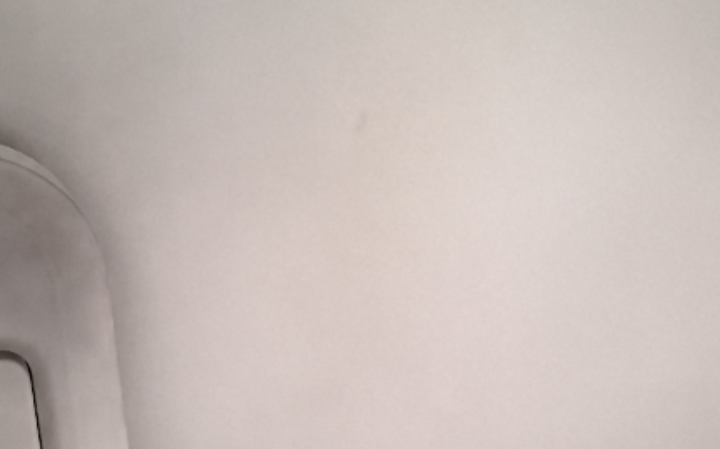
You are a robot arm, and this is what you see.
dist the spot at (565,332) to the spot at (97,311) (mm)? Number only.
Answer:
84
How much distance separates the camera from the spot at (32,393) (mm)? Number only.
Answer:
155
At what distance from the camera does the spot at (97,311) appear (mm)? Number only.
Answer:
152
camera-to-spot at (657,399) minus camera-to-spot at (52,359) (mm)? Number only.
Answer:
62
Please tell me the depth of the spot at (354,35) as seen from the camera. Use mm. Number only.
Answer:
183
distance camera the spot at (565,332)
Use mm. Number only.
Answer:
203
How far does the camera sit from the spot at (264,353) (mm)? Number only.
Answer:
187
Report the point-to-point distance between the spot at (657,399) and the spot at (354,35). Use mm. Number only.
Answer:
83
